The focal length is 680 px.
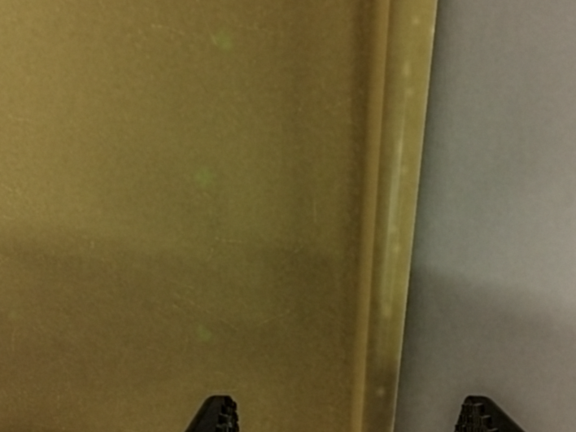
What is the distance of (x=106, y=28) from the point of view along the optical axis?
10.1 cm

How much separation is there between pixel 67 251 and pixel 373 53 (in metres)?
0.073

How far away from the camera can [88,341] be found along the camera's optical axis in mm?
140

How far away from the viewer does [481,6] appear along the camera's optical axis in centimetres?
8.3

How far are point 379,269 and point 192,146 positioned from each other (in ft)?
0.119

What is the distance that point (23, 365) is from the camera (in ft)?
0.502

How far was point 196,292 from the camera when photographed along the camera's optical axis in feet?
0.400

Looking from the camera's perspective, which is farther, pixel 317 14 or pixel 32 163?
pixel 32 163

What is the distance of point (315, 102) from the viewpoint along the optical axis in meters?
0.095

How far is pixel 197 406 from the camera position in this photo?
13.8 centimetres

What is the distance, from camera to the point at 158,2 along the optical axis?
9.6cm

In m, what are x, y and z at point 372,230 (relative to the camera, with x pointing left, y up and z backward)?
(-0.011, -0.002, -0.091)

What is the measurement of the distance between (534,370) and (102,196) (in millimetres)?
78

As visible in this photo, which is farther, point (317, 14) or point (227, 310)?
point (227, 310)

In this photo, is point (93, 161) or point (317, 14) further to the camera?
point (93, 161)

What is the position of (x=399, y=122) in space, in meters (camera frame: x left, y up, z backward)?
(-0.013, 0.011, -0.079)

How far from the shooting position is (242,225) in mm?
111

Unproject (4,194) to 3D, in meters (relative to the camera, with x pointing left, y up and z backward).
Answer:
(0.053, 0.004, -0.127)

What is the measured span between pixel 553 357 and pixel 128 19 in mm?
82

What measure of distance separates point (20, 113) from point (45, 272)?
34 millimetres
